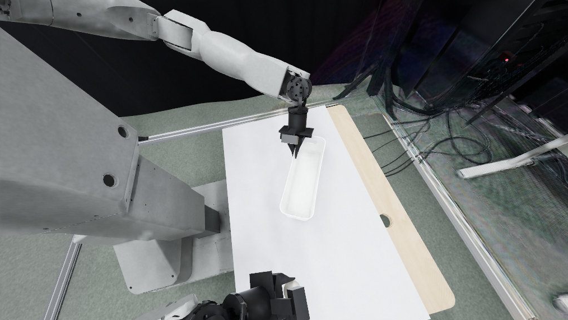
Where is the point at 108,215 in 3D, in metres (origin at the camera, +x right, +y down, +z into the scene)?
(-0.384, 0.122, 0.384)

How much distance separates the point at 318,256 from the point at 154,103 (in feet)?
6.52

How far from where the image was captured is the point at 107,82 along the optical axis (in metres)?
1.48

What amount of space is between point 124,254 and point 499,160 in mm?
2341

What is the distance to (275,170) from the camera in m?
0.69

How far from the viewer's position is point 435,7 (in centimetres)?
116.9

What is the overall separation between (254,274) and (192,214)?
44.5cm

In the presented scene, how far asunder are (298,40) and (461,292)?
196.1 cm

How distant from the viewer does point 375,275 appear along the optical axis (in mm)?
503

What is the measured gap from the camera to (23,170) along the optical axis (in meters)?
0.23

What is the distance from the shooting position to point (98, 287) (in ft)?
3.58

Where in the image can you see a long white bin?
(307, 157)

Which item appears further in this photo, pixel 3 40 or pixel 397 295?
pixel 397 295

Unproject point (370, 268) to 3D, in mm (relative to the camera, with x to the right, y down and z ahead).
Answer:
(257, 320, 512)

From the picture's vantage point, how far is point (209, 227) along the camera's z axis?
0.84 meters

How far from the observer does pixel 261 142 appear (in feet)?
2.50

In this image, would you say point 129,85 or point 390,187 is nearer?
point 390,187

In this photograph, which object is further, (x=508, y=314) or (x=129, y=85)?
(x=129, y=85)
